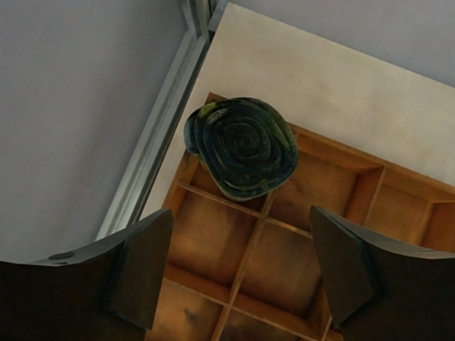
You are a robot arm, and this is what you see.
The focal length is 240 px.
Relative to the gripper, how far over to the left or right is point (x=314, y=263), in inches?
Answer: 3.1 in right
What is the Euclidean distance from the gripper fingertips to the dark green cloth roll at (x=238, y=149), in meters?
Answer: 0.063 m
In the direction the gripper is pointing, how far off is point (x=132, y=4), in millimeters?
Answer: 189 mm
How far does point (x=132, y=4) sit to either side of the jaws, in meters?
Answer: 0.094 m left
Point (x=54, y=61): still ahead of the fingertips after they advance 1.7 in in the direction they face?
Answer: Yes
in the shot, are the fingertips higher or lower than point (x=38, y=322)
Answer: Higher
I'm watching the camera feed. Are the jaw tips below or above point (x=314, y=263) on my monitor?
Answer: Above
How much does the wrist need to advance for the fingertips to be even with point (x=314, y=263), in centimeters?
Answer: 1.2 cm
